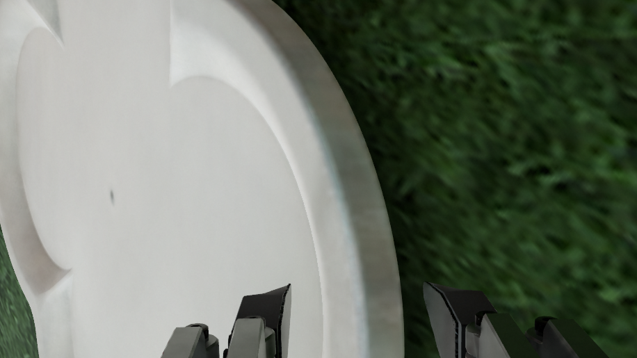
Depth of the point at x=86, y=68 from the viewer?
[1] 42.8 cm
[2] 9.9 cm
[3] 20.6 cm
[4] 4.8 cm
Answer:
[1]
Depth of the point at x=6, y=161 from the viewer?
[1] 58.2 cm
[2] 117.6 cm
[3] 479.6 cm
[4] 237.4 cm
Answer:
[1]
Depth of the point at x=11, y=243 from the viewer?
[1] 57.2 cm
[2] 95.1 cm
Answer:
[1]
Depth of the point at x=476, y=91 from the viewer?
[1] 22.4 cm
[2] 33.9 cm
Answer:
[1]
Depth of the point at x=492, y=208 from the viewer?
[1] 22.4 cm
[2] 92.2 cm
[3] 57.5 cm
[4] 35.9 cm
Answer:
[1]
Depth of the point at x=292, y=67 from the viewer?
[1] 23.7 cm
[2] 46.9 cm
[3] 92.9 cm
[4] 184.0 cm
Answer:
[1]
